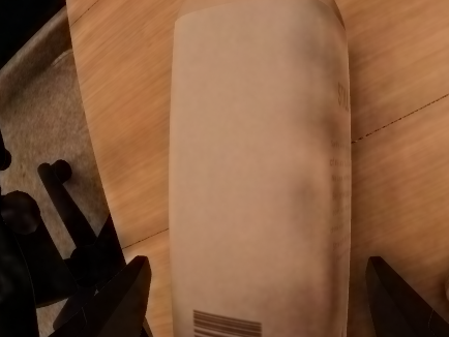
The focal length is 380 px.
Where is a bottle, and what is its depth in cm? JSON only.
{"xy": [238, 274], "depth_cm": 10.6}
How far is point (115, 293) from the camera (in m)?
0.11
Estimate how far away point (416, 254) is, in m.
0.14
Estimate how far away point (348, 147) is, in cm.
13.1
